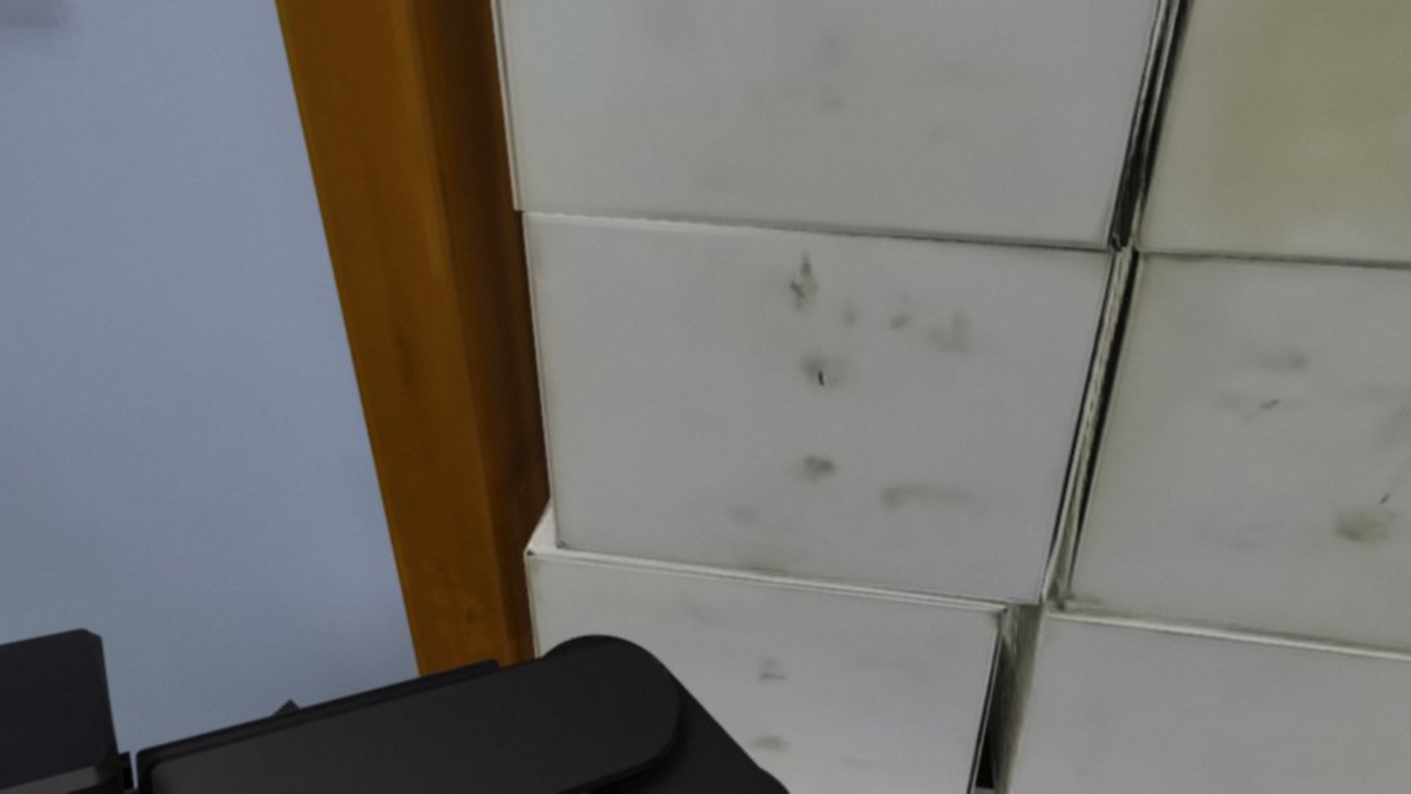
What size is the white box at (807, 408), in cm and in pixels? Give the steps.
True size ≈ 28.6 cm
Edge pixels: (540, 398), (1086, 420)
Size in the image = √((1086 − 540)² + (420 − 398)²) = 546 px
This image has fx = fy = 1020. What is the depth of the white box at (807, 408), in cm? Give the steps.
Depth = focal length × true size / size in the image = 1020 × 28.6 / 546 = 53.4 cm
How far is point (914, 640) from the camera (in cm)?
59.7
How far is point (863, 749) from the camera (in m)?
0.649
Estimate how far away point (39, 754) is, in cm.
23.0
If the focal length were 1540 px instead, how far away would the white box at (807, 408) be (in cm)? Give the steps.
Depth = focal length × true size / size in the image = 1540 × 28.6 / 546 = 80.7 cm
